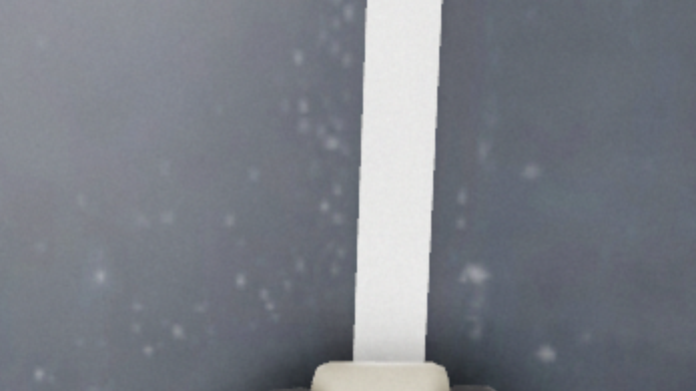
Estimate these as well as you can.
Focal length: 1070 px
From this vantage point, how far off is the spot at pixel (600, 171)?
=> 12.7 cm
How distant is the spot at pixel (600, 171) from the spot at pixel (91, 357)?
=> 6.7 cm
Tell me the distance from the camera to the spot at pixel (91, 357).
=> 13.6 cm
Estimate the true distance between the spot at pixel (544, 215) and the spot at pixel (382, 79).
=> 2.6 cm
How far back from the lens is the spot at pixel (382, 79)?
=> 12.5 cm
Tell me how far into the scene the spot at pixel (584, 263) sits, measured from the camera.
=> 13.0 cm
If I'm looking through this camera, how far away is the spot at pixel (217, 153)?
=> 12.8 cm
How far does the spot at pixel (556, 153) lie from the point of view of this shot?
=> 12.7 cm
